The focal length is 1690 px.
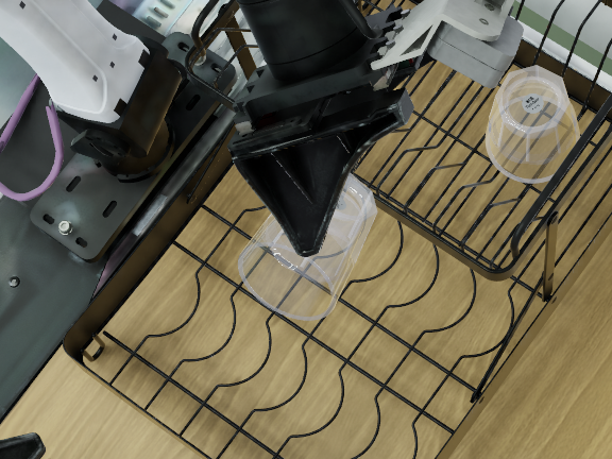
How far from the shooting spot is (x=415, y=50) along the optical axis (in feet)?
2.827

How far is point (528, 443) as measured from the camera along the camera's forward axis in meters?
1.283

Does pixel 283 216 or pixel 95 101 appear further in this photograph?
pixel 95 101

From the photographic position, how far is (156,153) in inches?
52.85

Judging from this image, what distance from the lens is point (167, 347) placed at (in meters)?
1.343

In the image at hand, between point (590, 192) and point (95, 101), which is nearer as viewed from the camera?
point (95, 101)

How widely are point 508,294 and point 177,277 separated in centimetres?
26.8

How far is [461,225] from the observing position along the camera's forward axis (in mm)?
1343

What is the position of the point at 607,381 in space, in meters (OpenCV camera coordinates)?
(0.231, 0.117, 1.289)

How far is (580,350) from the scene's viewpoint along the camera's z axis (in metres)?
1.300

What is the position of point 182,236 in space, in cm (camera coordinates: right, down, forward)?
(-10.1, 0.6, 137.1)

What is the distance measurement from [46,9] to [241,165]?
273 mm

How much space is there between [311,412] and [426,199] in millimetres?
195

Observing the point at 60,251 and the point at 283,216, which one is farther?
the point at 60,251

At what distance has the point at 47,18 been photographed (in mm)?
1120

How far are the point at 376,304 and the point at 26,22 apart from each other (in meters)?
0.382

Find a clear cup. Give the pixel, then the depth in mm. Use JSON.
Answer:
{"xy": [528, 111], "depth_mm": 1083}

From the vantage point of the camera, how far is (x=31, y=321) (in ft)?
4.472
